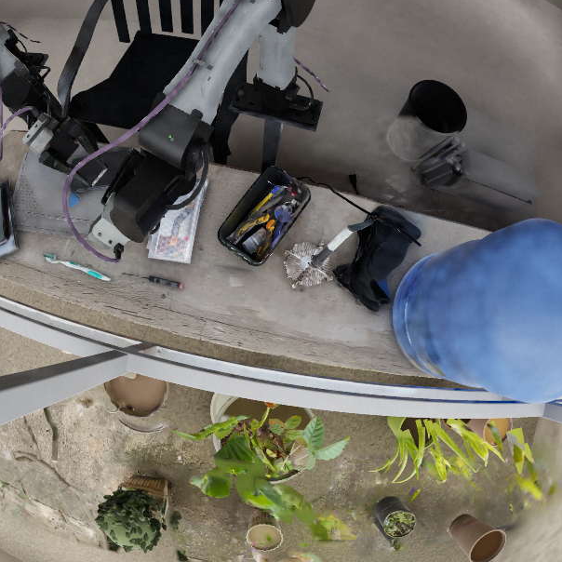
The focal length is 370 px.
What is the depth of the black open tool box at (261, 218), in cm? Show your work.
True size: about 19.9 cm
Edge pixels: (235, 254), (292, 176)
Size in the image = sqrt((292 - 235)^2 + (254 - 176)^2) = 97 px
Depth = focal length * true size / size in the image = 370 * 19.9 / 97 = 75.9 cm
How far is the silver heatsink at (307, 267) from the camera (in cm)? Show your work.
True size: about 8.8 cm
Edge pixels: (303, 242), (311, 284)
Size in the image = sqrt((311 - 303)^2 + (284 - 242)^2) = 43 px
Depth = focal length * true size / size in the image = 370 * 8.8 / 43 = 75.7 cm
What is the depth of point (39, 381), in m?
0.221
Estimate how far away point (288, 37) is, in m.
0.512
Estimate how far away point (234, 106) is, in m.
0.787
